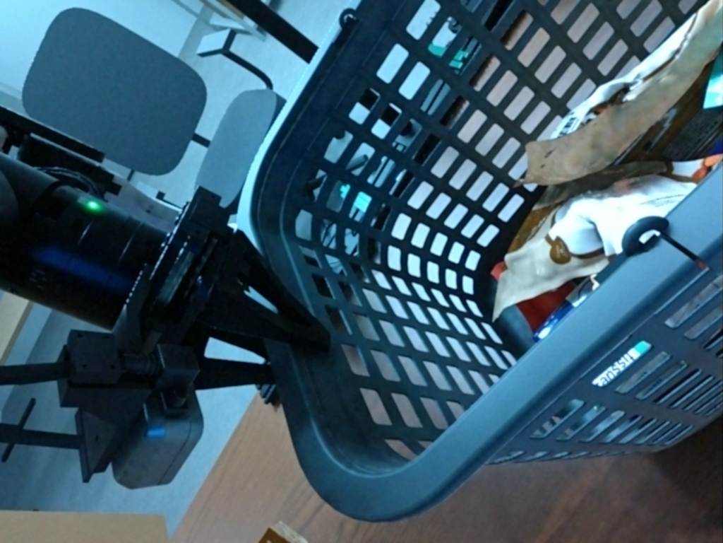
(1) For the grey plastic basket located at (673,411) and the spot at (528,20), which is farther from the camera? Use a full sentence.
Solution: For the grey plastic basket located at (673,411) versus the spot at (528,20), the deeper object is the spot at (528,20).
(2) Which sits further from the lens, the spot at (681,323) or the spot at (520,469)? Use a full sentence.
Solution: Of the spot at (520,469) and the spot at (681,323), the camera is farther from the spot at (520,469).
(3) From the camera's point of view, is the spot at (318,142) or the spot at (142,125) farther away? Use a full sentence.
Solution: Of the two, the spot at (142,125) and the spot at (318,142), the farther is the spot at (142,125).
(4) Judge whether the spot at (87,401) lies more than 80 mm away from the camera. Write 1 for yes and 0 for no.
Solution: 1
